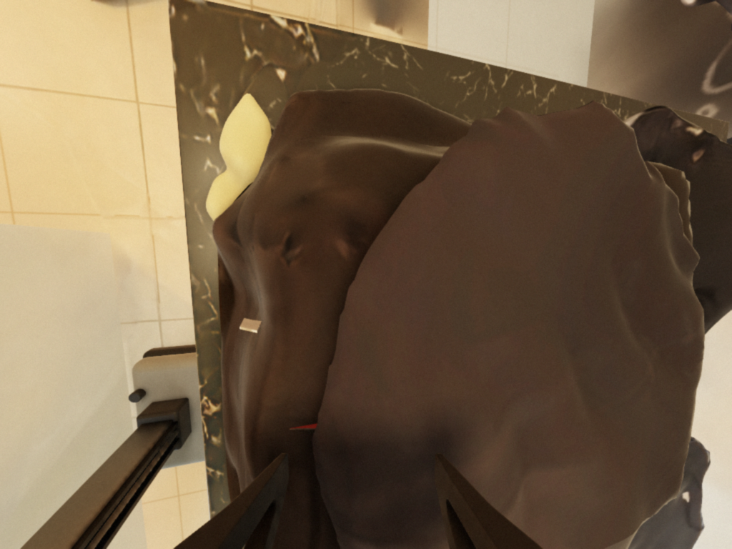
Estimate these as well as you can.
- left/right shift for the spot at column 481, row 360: right: 6.2 centimetres
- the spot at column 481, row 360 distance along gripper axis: 1.8 centimetres
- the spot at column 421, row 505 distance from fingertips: 4.8 centimetres
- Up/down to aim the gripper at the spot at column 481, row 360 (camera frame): up
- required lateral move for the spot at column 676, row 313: right
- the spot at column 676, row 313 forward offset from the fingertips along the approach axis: 5.1 centimetres
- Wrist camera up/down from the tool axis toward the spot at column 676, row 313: up
